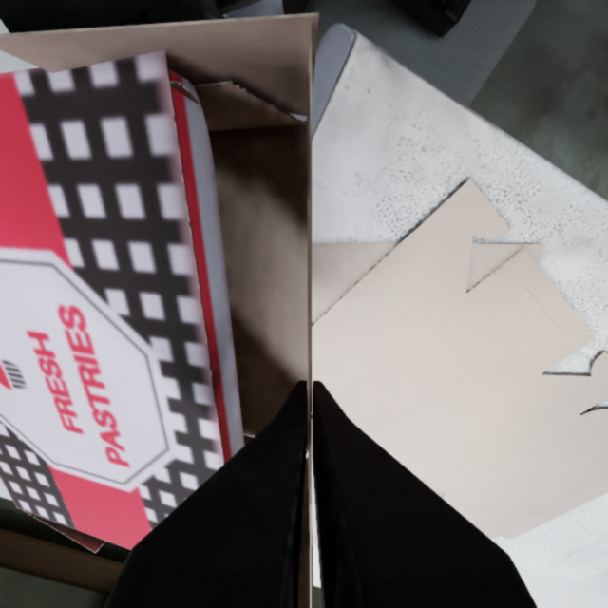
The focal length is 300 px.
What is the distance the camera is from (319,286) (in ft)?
0.89

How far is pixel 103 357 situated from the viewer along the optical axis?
9.4 centimetres

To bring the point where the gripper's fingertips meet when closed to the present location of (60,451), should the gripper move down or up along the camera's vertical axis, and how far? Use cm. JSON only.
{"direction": "down", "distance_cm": 2.7}

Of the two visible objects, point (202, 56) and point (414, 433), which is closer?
point (202, 56)

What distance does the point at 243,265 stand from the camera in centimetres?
15.4

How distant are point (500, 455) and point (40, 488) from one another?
16.69 inches

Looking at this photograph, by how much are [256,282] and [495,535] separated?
51.3 cm

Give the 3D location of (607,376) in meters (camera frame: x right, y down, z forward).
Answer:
(0.311, 0.074, 0.306)

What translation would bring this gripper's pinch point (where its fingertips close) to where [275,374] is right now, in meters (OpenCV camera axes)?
(-0.019, 0.008, 0.063)

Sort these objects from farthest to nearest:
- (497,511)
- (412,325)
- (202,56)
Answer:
(497,511)
(412,325)
(202,56)

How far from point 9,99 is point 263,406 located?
0.17 meters

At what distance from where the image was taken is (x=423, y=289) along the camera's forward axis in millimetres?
268

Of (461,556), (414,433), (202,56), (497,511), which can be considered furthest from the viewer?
(497,511)

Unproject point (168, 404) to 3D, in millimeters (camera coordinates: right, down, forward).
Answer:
(-43, 31, 94)

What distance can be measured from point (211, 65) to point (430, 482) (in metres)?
0.45

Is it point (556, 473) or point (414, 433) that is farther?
point (556, 473)

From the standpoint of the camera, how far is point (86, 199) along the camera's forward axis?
0.07 metres

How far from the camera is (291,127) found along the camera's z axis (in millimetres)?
124

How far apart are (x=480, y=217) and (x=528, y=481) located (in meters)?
0.34

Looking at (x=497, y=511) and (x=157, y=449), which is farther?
(x=497, y=511)

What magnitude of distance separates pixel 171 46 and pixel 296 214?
0.08 metres

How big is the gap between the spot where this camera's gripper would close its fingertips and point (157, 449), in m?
0.06

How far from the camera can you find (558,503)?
38.7cm

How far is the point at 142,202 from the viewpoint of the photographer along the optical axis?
70 millimetres

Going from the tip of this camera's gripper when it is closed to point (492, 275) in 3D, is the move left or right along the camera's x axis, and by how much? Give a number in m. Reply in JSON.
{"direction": "right", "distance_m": 0.164}

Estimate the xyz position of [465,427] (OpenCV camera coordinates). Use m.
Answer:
(0.182, 0.139, 0.335)

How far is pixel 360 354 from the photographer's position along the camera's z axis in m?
0.30
